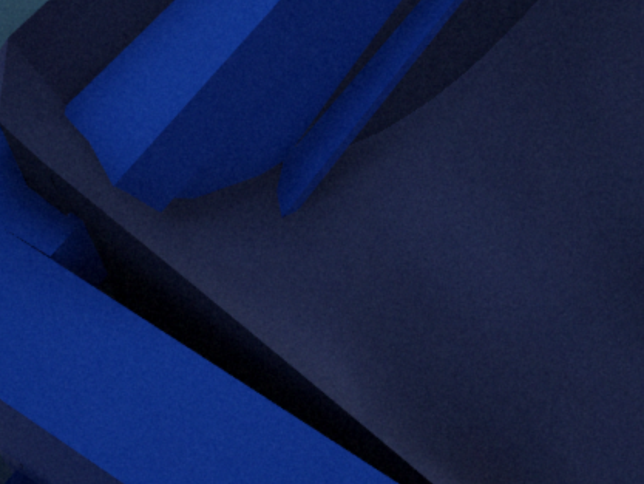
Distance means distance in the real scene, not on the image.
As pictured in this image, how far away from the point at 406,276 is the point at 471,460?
0.073 metres

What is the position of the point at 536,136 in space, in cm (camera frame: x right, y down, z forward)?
(7.8, -3.8, 52.3)

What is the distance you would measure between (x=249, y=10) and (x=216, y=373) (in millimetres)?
90

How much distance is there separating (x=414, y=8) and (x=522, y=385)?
0.403ft

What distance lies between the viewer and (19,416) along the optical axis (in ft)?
0.868

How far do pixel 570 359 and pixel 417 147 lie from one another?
0.088 m

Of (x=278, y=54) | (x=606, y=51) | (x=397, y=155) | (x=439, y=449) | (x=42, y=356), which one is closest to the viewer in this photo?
(x=42, y=356)

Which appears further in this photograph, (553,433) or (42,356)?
(553,433)

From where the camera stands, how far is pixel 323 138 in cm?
40.7

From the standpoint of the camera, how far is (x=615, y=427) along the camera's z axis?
47.6 centimetres

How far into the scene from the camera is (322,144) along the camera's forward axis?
1.331ft

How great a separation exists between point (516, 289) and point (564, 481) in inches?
3.00

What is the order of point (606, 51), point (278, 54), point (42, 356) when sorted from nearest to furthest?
1. point (42, 356)
2. point (278, 54)
3. point (606, 51)

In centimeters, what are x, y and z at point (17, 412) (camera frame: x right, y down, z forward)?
(-5.6, 3.1, 26.3)

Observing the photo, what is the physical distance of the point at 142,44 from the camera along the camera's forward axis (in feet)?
1.020

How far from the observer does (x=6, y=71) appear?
27.3 centimetres

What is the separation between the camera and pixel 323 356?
31.9 centimetres

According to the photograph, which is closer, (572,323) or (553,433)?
(553,433)

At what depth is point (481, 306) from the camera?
1.518ft

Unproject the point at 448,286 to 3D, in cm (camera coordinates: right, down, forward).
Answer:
(4.0, 1.4, 45.4)

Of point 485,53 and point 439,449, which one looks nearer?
point 439,449

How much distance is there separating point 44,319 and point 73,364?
0.011 m

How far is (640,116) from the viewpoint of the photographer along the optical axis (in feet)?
1.859
